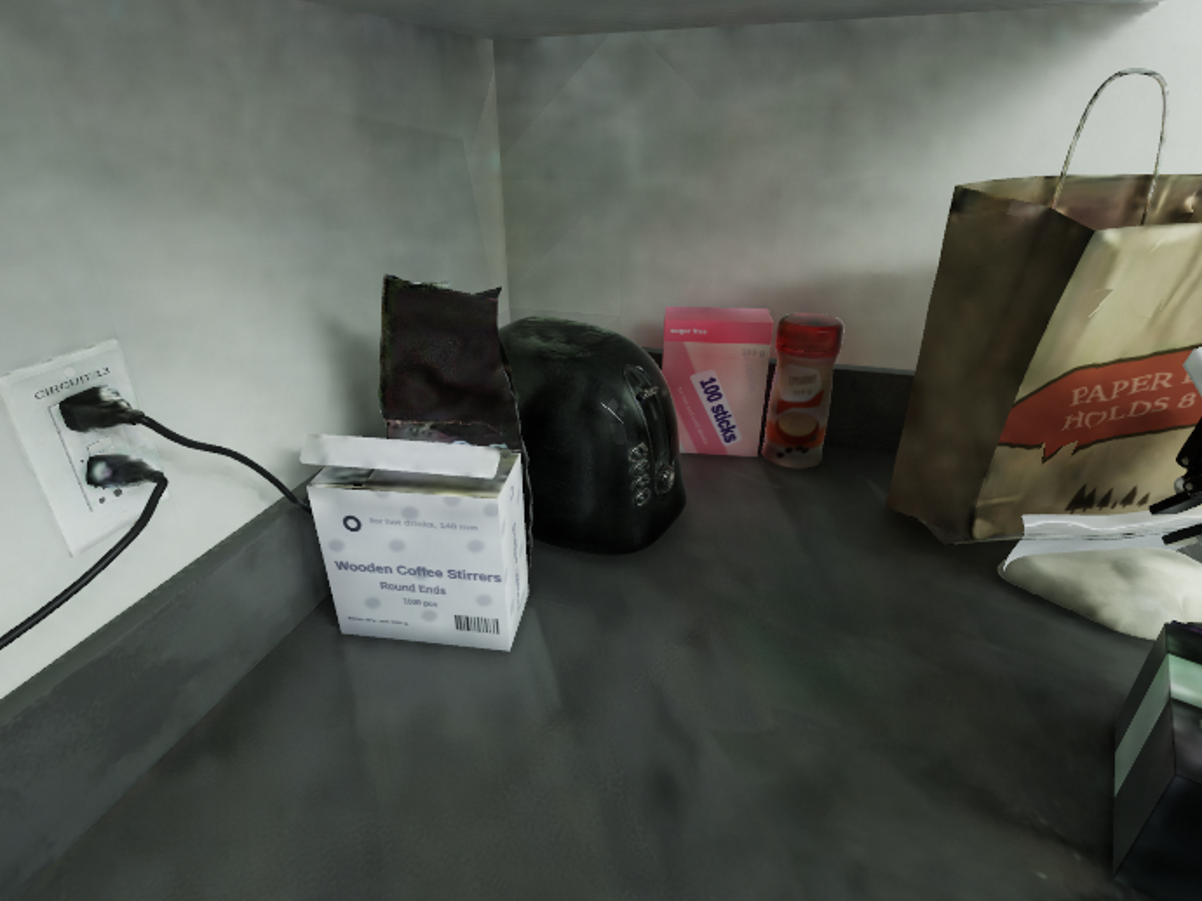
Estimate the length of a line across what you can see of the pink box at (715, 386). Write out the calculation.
Physical size ≈ 17.7 cm
Edges: (712, 454), (719, 307)
Size in pixels = sqrt((719 - 712)^2 + (454 - 307)^2) = 147 px
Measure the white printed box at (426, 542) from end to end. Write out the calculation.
Physical size ≈ 16.0 cm
Edges: (317, 534), (525, 551)
Size in pixels = sqrt((525 - 317)^2 + (551 - 534)^2) = 209 px
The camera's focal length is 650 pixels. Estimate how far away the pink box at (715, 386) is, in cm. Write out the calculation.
Distance from the camera = focal length * physical size / size in pixels = 650 * 17.7 / 147 = 78.3 cm
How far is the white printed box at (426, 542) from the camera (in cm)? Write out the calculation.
Distance from the camera = focal length * physical size / size in pixels = 650 * 16.0 / 209 = 49.8 cm
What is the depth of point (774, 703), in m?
0.462
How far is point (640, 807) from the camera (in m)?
0.394
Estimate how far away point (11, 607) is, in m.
0.350
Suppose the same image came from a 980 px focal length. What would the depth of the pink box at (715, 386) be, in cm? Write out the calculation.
Distance from the camera = focal length * physical size / size in pixels = 980 * 17.7 / 147 = 118.0 cm
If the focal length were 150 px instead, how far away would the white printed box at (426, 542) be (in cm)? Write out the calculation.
Distance from the camera = focal length * physical size / size in pixels = 150 * 16.0 / 209 = 11.5 cm
